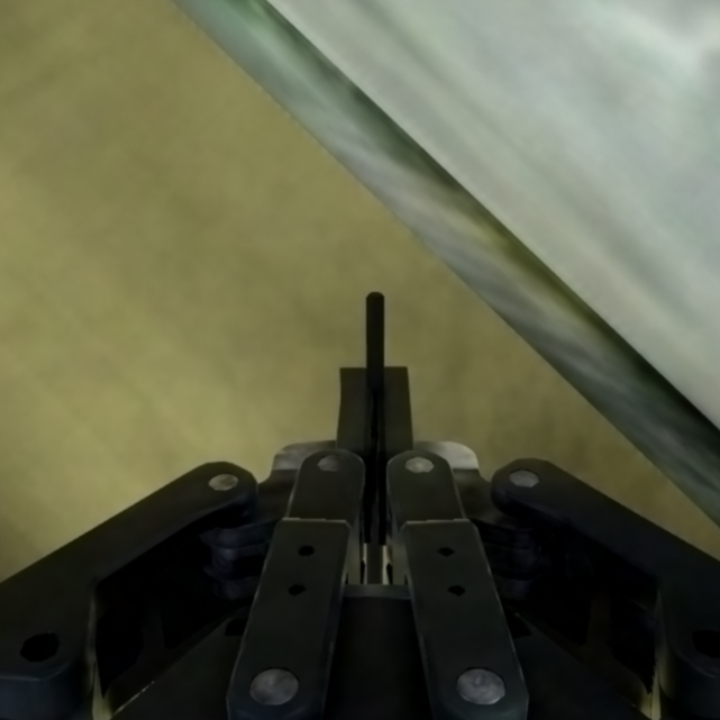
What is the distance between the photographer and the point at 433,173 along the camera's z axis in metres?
0.147

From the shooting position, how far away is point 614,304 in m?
0.142

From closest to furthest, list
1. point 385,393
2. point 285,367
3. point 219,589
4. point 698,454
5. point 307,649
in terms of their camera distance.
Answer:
point 307,649 → point 698,454 → point 219,589 → point 385,393 → point 285,367

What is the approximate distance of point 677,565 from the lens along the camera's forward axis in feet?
0.499

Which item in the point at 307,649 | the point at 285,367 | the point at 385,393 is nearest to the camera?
the point at 307,649

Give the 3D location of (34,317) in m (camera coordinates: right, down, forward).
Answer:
(-0.099, -0.013, 0.300)

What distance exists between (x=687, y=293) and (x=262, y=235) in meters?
0.185

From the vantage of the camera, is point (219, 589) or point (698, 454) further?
point (219, 589)

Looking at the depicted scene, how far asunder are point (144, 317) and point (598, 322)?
0.188m

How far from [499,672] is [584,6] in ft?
0.320

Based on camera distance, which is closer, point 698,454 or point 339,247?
point 698,454

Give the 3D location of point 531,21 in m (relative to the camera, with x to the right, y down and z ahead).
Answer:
(0.026, -0.052, 0.147)

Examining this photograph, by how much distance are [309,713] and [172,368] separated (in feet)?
0.619

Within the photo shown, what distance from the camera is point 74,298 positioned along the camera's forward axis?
301 millimetres

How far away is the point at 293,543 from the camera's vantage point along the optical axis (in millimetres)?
152

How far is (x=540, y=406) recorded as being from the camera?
1.005 ft

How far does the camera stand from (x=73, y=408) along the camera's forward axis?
29.7cm

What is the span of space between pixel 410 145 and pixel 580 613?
0.287 ft

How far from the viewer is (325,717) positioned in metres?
0.130

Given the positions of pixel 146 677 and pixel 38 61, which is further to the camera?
pixel 38 61

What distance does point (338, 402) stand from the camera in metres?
0.303

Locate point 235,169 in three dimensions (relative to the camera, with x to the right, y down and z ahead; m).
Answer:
(-0.040, -0.061, 0.310)

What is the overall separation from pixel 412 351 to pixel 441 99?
0.543 feet
